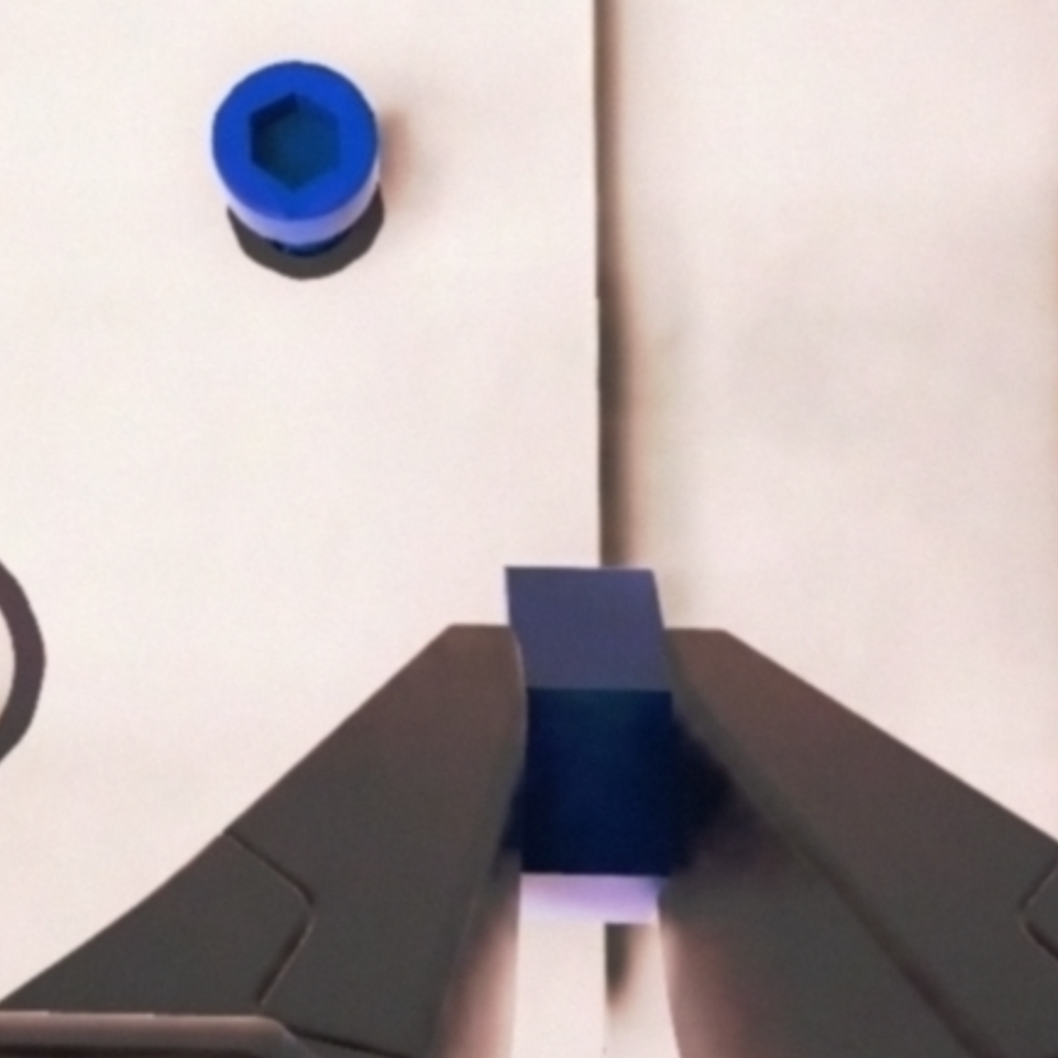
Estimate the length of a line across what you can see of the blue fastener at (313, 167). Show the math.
True size ≈ 1.3 cm
Edge pixels: (233, 88), (360, 214)
Size in the image = √((360 - 233)² + (214 - 88)²) = 179 px
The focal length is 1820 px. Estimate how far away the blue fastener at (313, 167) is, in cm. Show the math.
Distance from the camera = focal length × true size / size in the image = 1820 × 1.3 / 179 = 13.2 cm
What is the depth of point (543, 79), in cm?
15.3
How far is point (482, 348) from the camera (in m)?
0.151
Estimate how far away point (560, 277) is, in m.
0.151
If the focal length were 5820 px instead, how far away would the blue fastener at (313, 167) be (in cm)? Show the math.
Distance from the camera = focal length × true size / size in the image = 5820 × 1.3 / 179 = 42.3 cm
